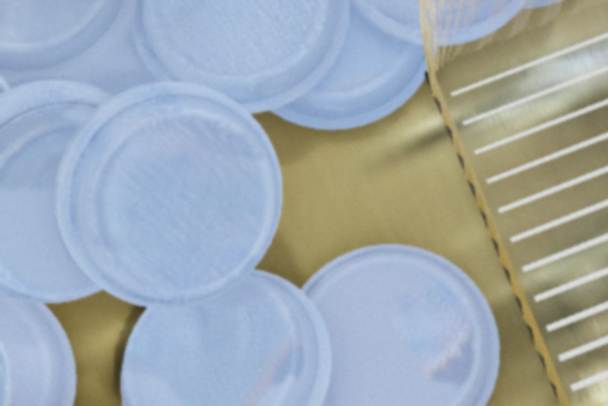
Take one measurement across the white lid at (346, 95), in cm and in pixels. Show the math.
Physical size ≈ 4.6 cm
Edges: (322, 129), (391, 35)
Apparent size = sqrt((391 - 322)^2 + (129 - 35)^2) = 117 px
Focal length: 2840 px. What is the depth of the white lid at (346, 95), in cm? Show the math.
Distance from the camera = focal length * physical size / apparent size = 2840 * 4.6 / 117 = 111.7 cm
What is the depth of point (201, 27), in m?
1.08
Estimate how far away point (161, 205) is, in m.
1.03
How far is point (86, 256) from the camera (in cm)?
103.8
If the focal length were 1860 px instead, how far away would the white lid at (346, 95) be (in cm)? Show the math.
Distance from the camera = focal length * physical size / apparent size = 1860 * 4.6 / 117 = 73.1 cm
